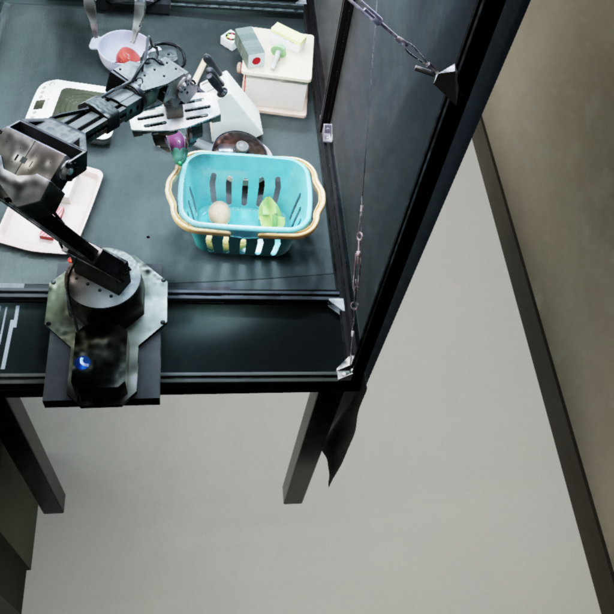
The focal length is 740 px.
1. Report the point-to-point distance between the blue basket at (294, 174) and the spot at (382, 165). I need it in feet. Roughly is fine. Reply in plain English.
The distance from the blue basket at (294, 174) to the spot at (382, 165) is 1 foot.
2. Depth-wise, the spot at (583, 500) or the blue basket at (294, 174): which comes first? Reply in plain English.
Between the spot at (583, 500) and the blue basket at (294, 174), the one that comes first in depth is the blue basket at (294, 174).
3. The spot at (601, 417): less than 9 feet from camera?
Yes
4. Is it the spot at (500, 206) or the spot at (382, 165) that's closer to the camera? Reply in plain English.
Between the spot at (382, 165) and the spot at (500, 206), the nearer to the camera turns out to be the spot at (382, 165).
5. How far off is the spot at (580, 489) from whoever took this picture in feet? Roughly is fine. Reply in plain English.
The spot at (580, 489) is at a depth of 7 feet.
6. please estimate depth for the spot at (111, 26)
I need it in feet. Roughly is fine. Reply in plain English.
The z-distance from the camera to the spot at (111, 26) is 6 feet.
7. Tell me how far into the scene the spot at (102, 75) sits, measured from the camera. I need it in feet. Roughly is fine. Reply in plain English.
By my estimate, the spot at (102, 75) is 5 feet from the camera.
